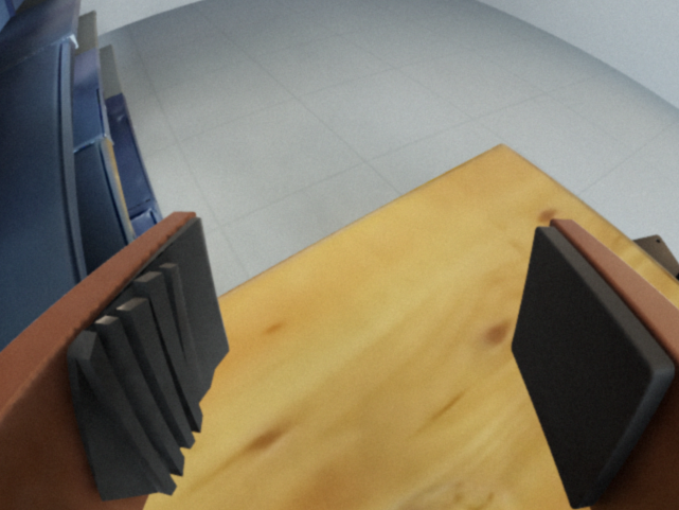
Operator: How far am I from the surface at (65, 241), measured at the fingertips? A rough figure will do.
Robot: roughly 15 in
Operator: Along the direction of approach, how far does the surface at (432, 424) lie ahead of the tips? A rough figure will do.
Robot: roughly 3 in
Operator: would 0.6 in of forward travel leave the gripper short of the surface at (456, 498)
(Y/N)
Robot: Y
Operator: How should I move — left/right, up/down — so the gripper aims at the surface at (456, 498)? A rough figure will do.
Robot: 1 in right, then 5 in down
Operator: For the next grasp on the surface at (432, 424), shift left or shift right?
Robot: right
